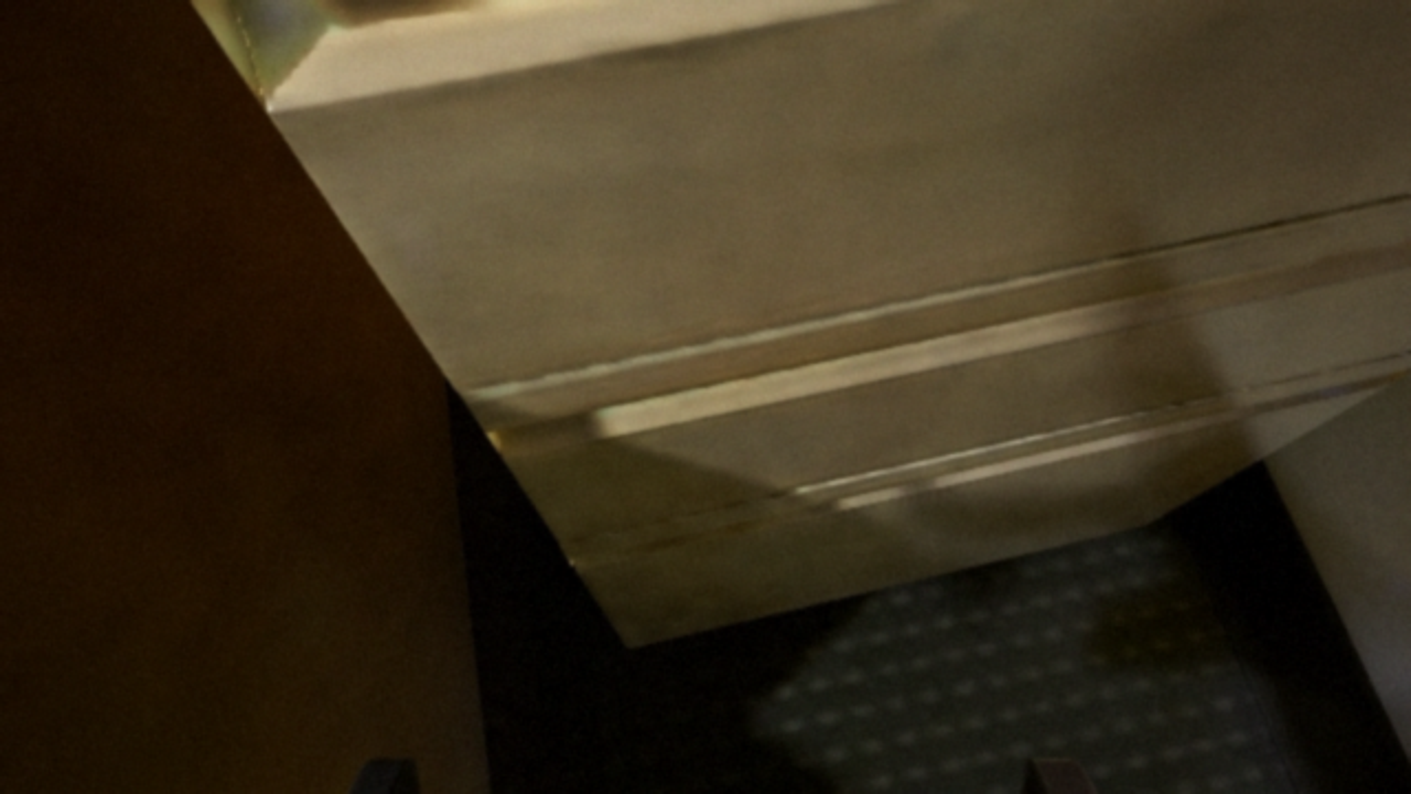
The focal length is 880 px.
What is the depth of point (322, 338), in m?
0.43
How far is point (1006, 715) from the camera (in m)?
0.68
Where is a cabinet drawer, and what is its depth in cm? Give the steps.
Position in the image: (1185, 459)
Opposite edges: (592, 595), (1298, 438)
Size in pixels = sqrt((1298 - 592)^2 + (595 - 438)^2) = 723 px
Real size: about 38.1 cm
Distance from the camera = focal length * real size / size in pixels = 880 * 38.1 / 723 = 46.4 cm
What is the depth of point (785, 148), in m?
0.15
